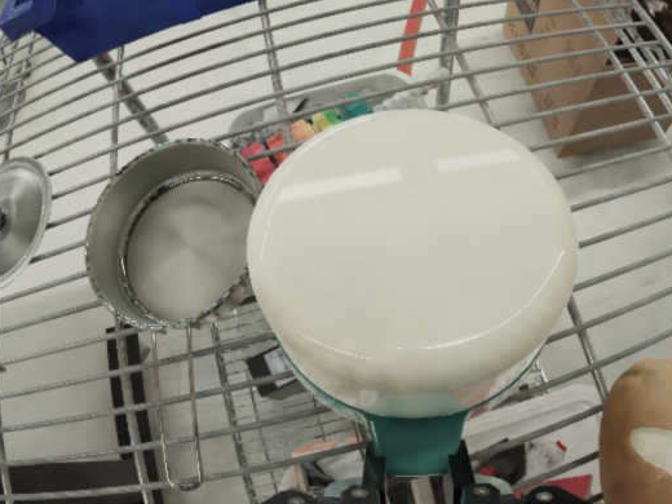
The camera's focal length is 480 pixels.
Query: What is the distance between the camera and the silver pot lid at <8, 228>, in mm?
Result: 269
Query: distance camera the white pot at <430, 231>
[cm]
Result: 15.8
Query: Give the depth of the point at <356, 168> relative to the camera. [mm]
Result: 177
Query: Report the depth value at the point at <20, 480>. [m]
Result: 0.496
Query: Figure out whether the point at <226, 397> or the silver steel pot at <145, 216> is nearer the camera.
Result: silver steel pot at <145, 216>
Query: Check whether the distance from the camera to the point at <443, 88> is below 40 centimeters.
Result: No.
